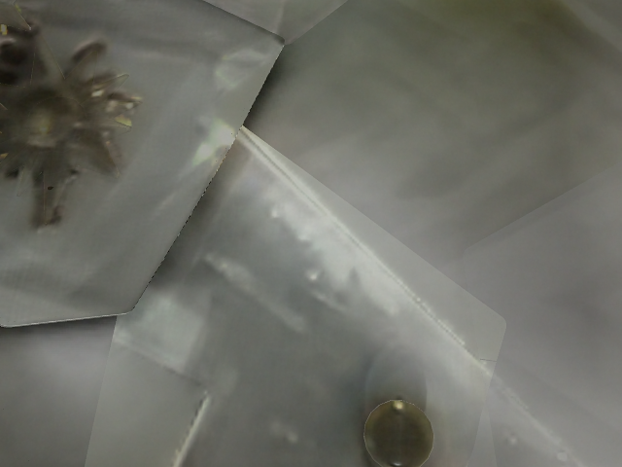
i need the depth for the point at (224, 159)
Tell me briefly.
=> In camera coordinates, the point at (224, 159) has a depth of 139 millimeters.
